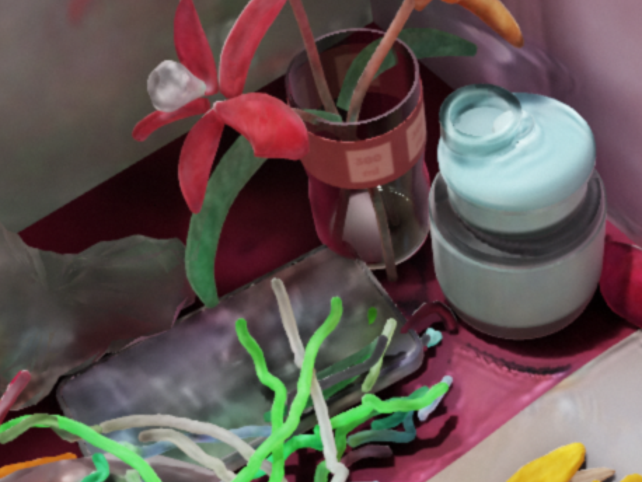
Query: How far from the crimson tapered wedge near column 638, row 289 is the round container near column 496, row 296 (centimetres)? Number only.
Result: 6.9
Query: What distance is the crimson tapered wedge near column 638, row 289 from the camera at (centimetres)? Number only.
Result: 58.1
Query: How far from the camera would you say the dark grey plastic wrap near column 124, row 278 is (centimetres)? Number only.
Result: 61.1
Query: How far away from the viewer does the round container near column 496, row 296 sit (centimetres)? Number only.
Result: 56.5
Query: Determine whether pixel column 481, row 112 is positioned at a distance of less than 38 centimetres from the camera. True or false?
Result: false
